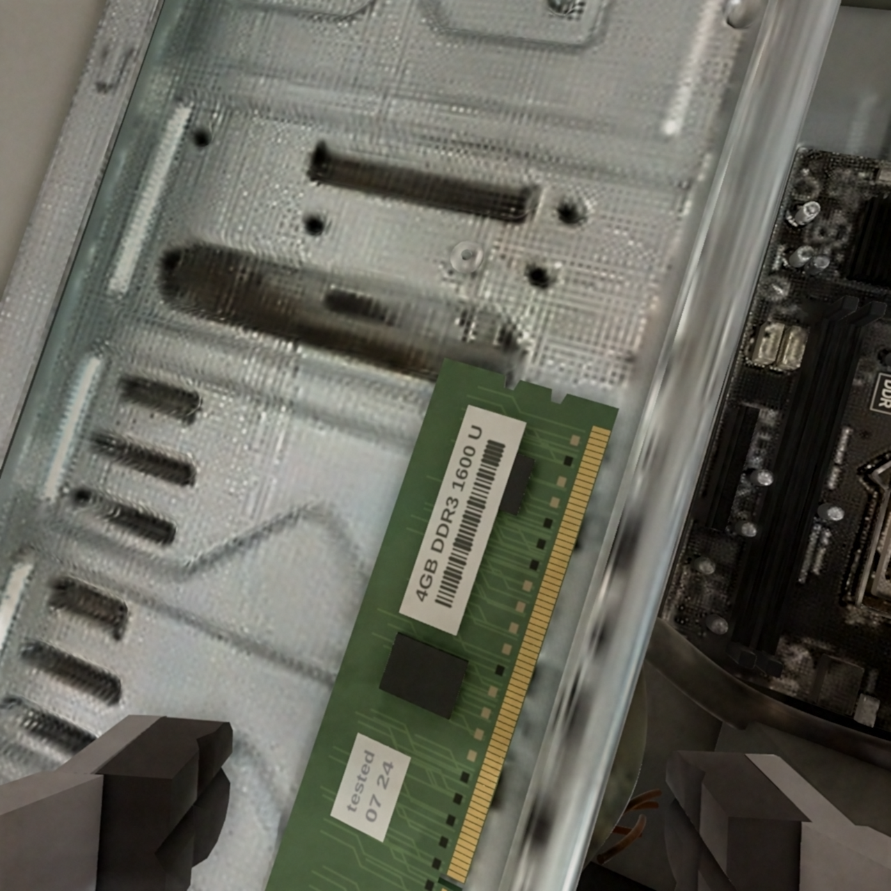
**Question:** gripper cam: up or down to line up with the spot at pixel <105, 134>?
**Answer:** up

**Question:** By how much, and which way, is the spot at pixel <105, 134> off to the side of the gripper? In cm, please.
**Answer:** left 6.4 centimetres

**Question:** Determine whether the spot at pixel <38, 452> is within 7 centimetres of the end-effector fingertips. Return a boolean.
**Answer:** false

